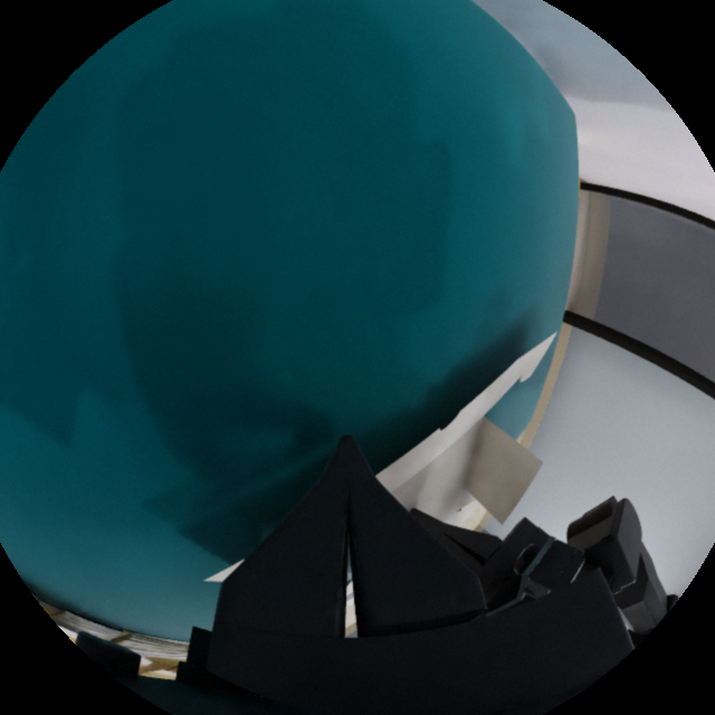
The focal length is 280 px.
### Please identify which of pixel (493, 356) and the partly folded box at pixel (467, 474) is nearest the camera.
pixel (493, 356)

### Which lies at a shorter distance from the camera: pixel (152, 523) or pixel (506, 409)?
pixel (152, 523)

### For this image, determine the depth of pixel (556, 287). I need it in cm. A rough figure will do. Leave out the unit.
22

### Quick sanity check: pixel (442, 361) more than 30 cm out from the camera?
no

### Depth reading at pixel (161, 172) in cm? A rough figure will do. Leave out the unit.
4

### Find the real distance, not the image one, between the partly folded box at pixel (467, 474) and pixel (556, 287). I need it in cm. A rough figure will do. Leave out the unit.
21

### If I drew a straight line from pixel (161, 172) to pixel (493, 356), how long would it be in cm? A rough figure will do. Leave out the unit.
20

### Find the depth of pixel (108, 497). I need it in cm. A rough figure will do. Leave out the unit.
6

